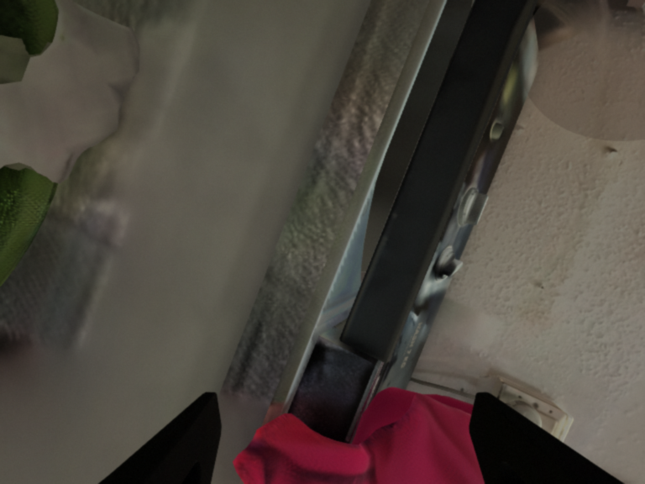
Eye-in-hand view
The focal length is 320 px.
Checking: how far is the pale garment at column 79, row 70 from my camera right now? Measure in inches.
8.6 inches
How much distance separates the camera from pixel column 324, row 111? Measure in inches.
7.4 inches
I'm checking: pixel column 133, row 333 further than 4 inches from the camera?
Yes
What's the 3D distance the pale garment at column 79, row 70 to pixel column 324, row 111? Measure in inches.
6.8 inches
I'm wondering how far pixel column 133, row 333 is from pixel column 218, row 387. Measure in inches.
2.9 inches
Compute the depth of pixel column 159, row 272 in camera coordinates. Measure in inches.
8.5 inches
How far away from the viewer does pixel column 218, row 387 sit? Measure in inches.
7.7 inches
